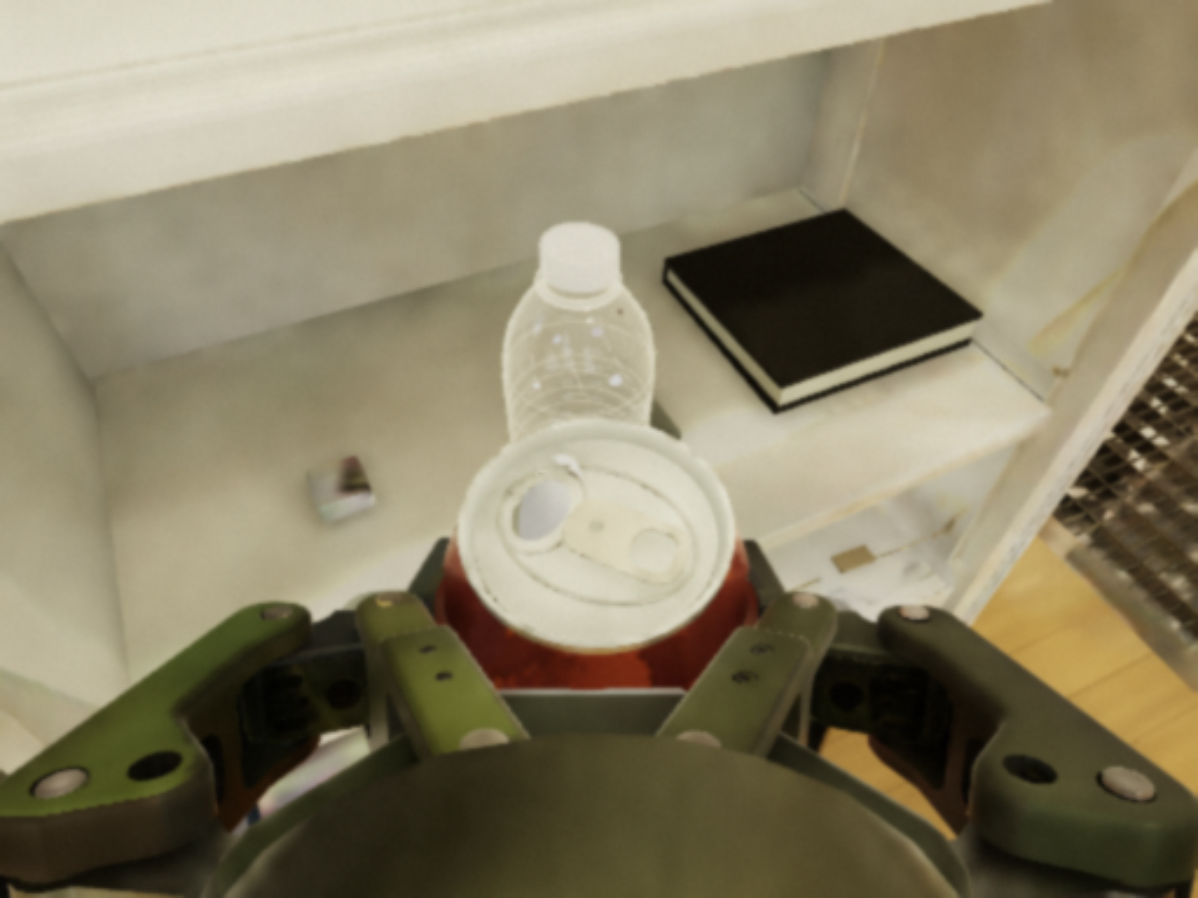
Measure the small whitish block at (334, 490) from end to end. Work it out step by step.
Actual size: about 2.9 cm
Opposite edges: (313, 498), (366, 480)
Size in the image = sqrt((366 - 313)^2 + (498 - 480)^2) = 56 px
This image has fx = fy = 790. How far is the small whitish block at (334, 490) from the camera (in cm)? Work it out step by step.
Depth = focal length * actual size / size in the image = 790 * 2.9 / 56 = 40.9 cm
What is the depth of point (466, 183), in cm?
53.4
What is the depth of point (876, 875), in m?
0.05
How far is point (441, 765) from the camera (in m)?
0.06
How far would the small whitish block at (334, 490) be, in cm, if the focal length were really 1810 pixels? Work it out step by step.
Depth = focal length * actual size / size in the image = 1810 * 2.9 / 56 = 93.7 cm
